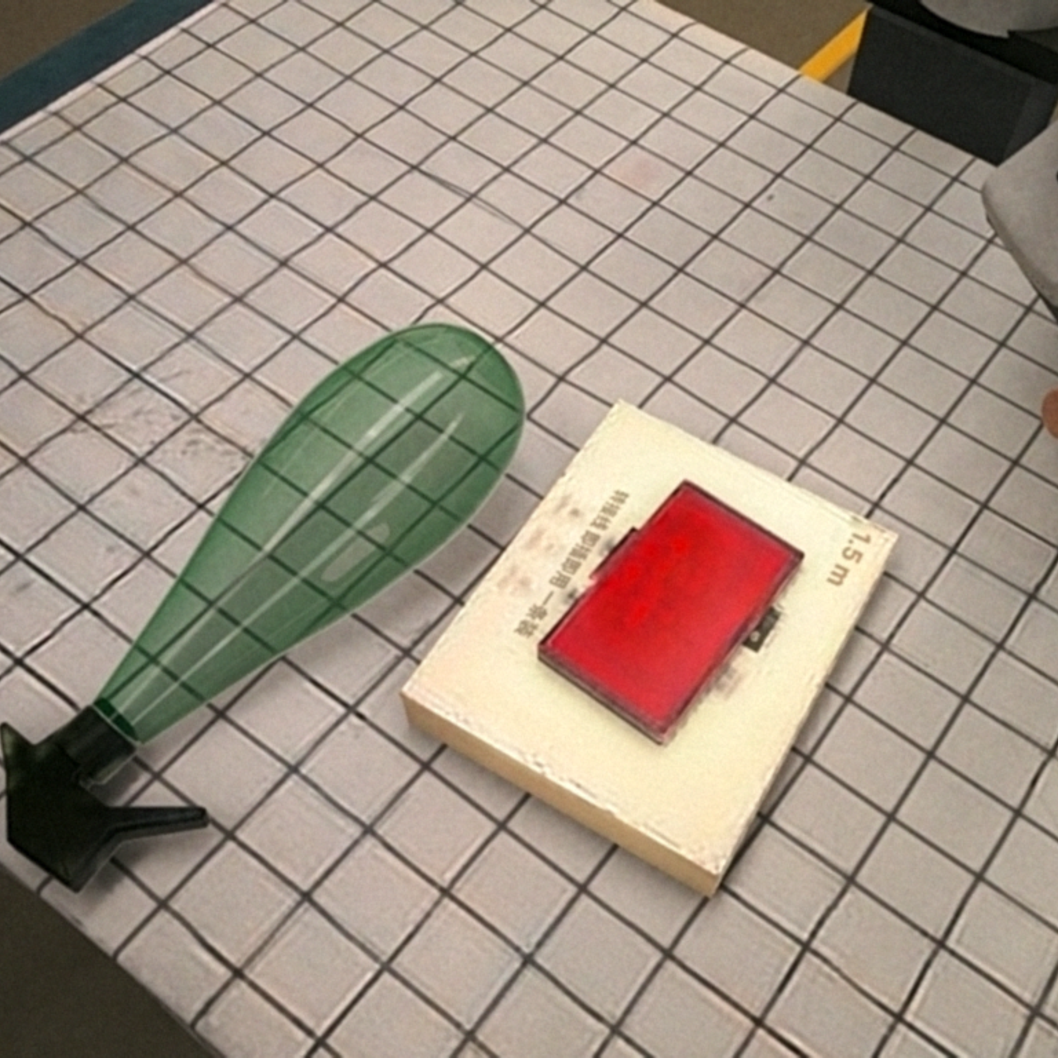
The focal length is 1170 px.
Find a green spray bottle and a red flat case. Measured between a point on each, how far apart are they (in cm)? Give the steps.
Green spray bottle: pixel (386, 475), depth ≈ 53.5 cm
Red flat case: pixel (681, 576), depth ≈ 56.1 cm
Gap across the image ≈ 14.3 cm
Depth gap = 56.1 - 53.5 = 2.6 cm
Straight-line distance = sqrt(gap across the image^2 + depth gap^2) = sqrt(14.3^2 + 2.6^2) = 14.5 cm
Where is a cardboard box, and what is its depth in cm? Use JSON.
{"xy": [648, 846], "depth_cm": 51.9}
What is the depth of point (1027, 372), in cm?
71.1
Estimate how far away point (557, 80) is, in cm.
82.8
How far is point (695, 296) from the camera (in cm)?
72.6
